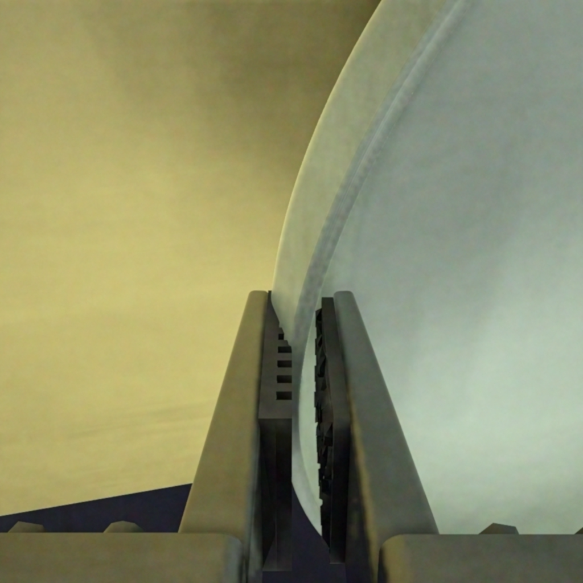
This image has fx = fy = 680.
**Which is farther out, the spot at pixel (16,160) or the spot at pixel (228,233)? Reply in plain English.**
From the camera's viewpoint, the farther of the spot at pixel (16,160) and the spot at pixel (228,233) is the spot at pixel (228,233).

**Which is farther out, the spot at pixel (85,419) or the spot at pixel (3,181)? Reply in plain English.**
From the camera's viewpoint, the farther of the spot at pixel (85,419) and the spot at pixel (3,181) is the spot at pixel (85,419).

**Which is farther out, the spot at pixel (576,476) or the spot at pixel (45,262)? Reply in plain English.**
From the camera's viewpoint, the farther of the spot at pixel (576,476) and the spot at pixel (45,262) is the spot at pixel (45,262).

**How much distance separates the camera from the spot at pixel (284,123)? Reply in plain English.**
From the viewpoint of this photo, the spot at pixel (284,123) is 23.6 centimetres away.

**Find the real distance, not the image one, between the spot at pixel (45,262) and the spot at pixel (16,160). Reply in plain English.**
As the crow flies, the spot at pixel (45,262) to the spot at pixel (16,160) is 4.6 centimetres.

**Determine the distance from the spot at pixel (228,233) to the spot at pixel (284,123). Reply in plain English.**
The distance of the spot at pixel (228,233) from the spot at pixel (284,123) is about 5.1 centimetres.

